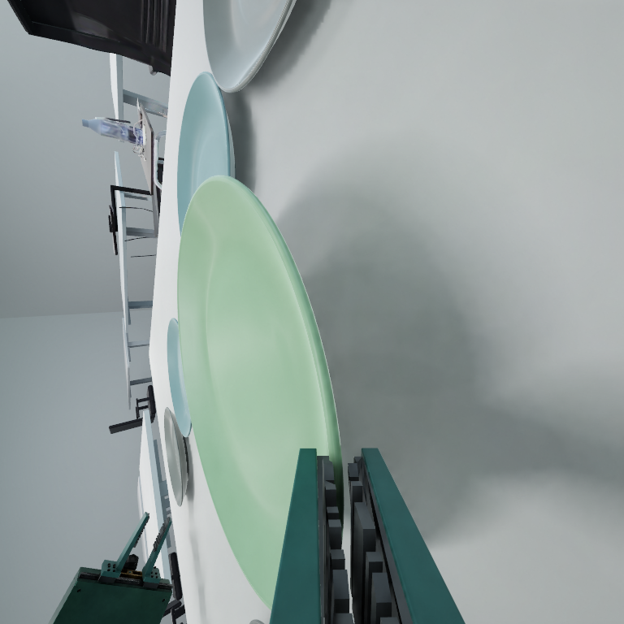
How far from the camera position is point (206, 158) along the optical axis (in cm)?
27.7

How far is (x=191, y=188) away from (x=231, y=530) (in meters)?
0.33

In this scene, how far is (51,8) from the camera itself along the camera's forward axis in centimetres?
84.7

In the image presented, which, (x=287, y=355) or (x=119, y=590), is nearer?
(x=287, y=355)

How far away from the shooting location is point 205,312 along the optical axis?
0.18 m

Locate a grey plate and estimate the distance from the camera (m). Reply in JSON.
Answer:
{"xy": [179, 480], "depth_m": 0.565}

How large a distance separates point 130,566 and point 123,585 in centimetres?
4.6

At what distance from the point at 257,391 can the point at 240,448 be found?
0.169 feet

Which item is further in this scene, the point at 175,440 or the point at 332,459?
the point at 175,440

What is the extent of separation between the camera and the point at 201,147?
290 millimetres

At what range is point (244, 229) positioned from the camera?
0.363 feet

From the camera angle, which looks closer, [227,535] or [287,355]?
[287,355]

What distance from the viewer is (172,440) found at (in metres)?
0.60

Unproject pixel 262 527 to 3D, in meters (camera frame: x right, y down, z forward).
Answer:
(-0.024, 0.103, 0.131)

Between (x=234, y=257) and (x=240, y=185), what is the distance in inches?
2.00

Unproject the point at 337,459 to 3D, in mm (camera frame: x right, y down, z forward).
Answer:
(6, 32, 60)

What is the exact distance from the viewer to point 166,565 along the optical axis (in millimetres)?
1170

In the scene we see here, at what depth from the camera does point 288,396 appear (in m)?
0.10
